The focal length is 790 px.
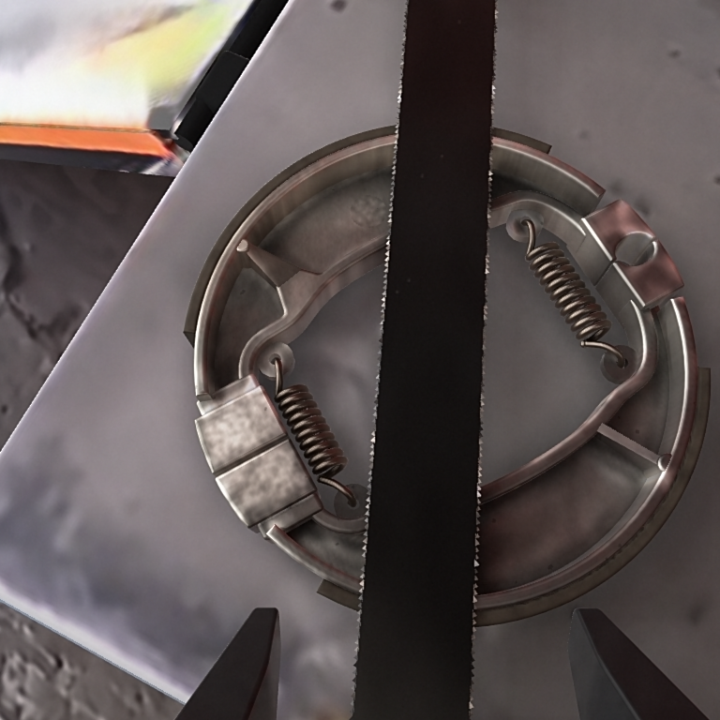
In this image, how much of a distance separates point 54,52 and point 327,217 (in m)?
0.157

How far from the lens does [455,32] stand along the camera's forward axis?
19.8 centimetres

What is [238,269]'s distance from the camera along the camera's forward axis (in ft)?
0.617

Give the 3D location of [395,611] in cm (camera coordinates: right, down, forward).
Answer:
(0.7, 5.0, 15.7)

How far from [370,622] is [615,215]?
10.9 cm

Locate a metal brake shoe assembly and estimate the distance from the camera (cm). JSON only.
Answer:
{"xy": [660, 405], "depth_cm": 18.0}

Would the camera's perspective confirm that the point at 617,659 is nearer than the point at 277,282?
Yes

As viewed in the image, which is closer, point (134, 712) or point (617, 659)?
point (617, 659)

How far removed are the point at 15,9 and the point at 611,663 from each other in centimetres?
33.2

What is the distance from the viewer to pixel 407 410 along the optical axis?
16.9cm

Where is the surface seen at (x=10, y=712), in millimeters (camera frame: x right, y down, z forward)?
(-153, 154, 345)

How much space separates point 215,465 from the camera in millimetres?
171

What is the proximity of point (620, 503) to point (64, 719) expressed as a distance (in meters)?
0.282

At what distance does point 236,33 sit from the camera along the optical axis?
0.236 m

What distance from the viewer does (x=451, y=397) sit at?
170 millimetres

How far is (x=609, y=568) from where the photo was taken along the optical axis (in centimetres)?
16.1

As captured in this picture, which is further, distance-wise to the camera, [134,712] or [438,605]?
[134,712]

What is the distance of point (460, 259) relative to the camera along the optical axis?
180 mm

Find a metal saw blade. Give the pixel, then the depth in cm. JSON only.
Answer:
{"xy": [435, 400], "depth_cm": 17.0}
